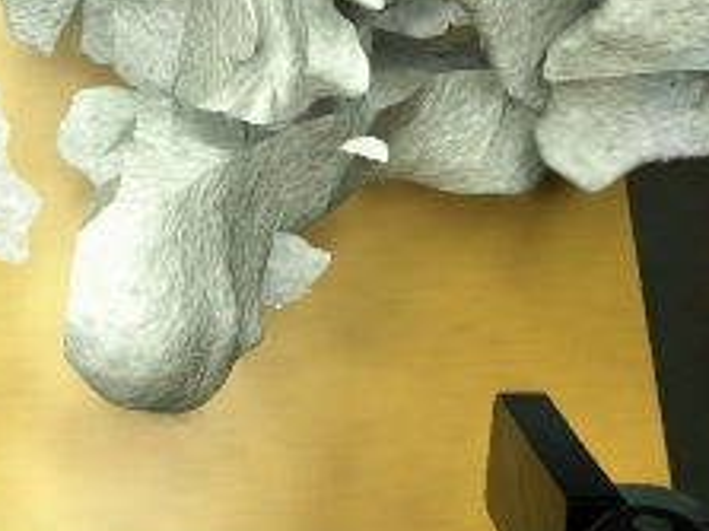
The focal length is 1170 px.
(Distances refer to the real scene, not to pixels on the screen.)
Operator: Say how far point x=11, y=310 is from point x=166, y=135.
Robot: Somewhere around 11.1 centimetres.
Operator: What is the distance between the camera and point x=650, y=453?
Robot: Somewhere near 34.7 centimetres.
Operator: What depth does the camera see point x=627, y=526 at?
Robot: 14.5 centimetres.
